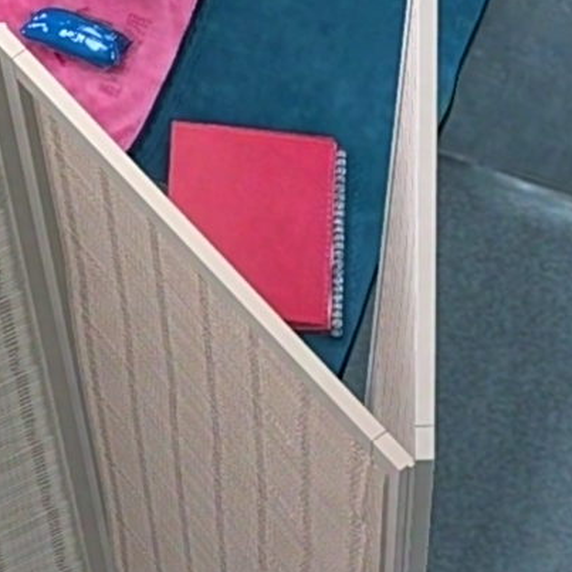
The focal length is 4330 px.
How far does the surface at (73, 312) lie from the point of view of this shot (feet)? Reply in plain English. Answer: Relative to the camera, the surface at (73, 312) sits at a depth of 13.2 ft.
How far does the folding screen at (136, 500) lie from the point of view of this shot (feet)? Reply in plain English. Answer: Relative to the camera, the folding screen at (136, 500) sits at a depth of 14.2 ft.
How far does the blue snack bar at (83, 40) lie from the point of view of this shot (feet)? Reply in plain English. Answer: Relative to the camera, the blue snack bar at (83, 40) sits at a depth of 15.0 ft.
How far does the surface at (67, 16) lie from the point of view of this shot (feet)? Reply in plain English. Answer: Relative to the camera, the surface at (67, 16) sits at a depth of 15.0 ft.
